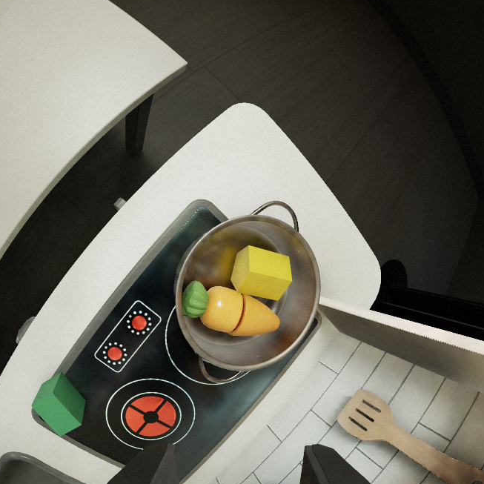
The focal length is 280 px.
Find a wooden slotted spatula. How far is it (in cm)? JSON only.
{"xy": [464, 479], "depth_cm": 10.2}
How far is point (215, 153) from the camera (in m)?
0.237
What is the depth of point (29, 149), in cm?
26.1
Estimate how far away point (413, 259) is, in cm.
122.7
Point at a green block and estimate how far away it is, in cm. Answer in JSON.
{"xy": [61, 396], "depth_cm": 17.6}
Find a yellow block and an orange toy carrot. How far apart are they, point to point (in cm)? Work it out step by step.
Yellow block: pixel (250, 272), depth: about 21.6 cm
Orange toy carrot: pixel (266, 320), depth: about 23.2 cm
Gap in the image plane: about 4.3 cm
Depth gap = 23.2 - 21.6 = 1.6 cm
Straight-line distance = sqrt(gap in the image plane^2 + depth gap^2) = sqrt(4.3^2 + 1.6^2) = 4.6 cm
